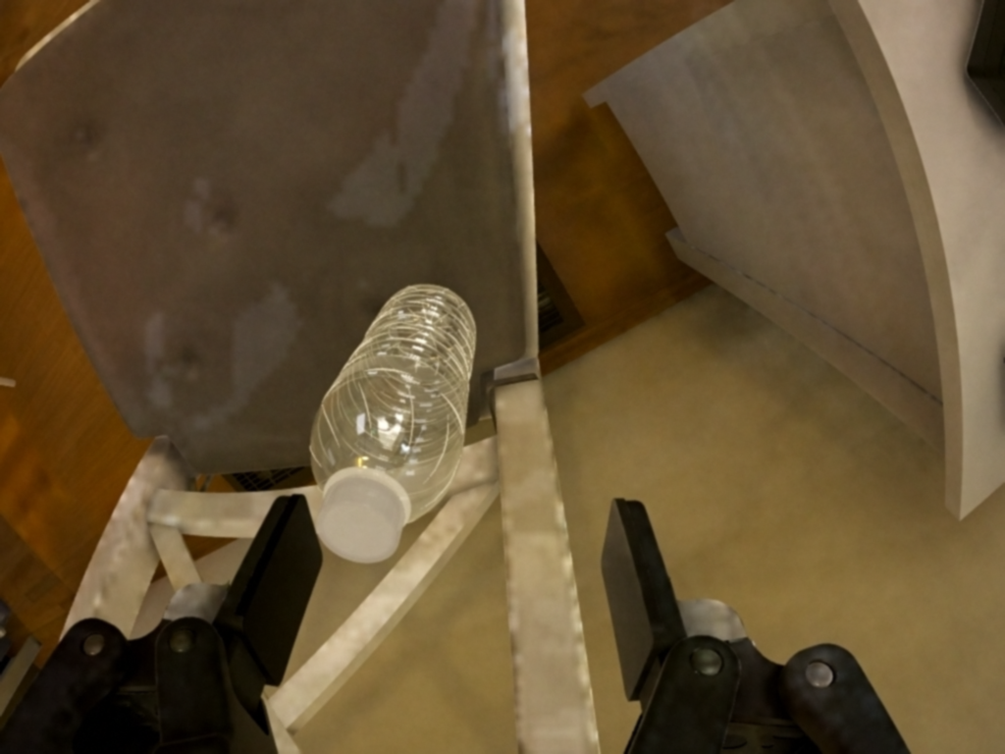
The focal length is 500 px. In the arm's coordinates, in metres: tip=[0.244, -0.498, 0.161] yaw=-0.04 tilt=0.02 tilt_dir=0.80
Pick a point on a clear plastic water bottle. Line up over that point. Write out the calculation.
Clear plastic water bottle: pixel (412, 363)
Going straight down, the gripper lands at: (481, 278)
Gap right in the picture ≈ -0.025 m
Gap up in the picture ≈ -0.004 m
Picture right, in the arm's axes = (cos(yaw), sin(yaw)) = (cos(-0.04), sin(-0.04)) = (0.999, -0.040)
Picture up, in the arm's axes = (-sin(yaw), cos(yaw)) = (0.040, 0.999)
Move = gap right × picture right + gap up × picture up = -0.025 × (0.999, -0.040) + (-0.004) × (0.040, 0.999) = (-0.025, -0.003) m
Target = tip + move = (0.244, -0.498) + (-0.025, -0.003) = (0.219, -0.501) m
Distance to move = √((-0.025)² + (-0.003)²) = 0.025 m
Lined up before moving (within 0.02 m)? 0.025 ≥ 0.02, so no
